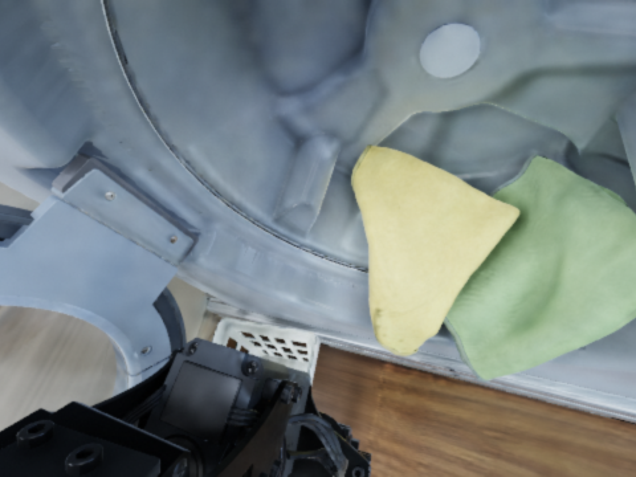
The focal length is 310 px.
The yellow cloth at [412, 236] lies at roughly 19.2cm from the camera.
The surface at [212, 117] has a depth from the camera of 16.6cm.
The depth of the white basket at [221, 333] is 29.1cm.
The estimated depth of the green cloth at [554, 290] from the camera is 15.9cm.
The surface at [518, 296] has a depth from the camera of 17.1cm.
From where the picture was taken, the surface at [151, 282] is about 17.0cm away.
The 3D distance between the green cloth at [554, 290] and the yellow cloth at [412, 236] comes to 7.5cm.
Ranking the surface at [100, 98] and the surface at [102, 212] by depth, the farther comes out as the surface at [102, 212].
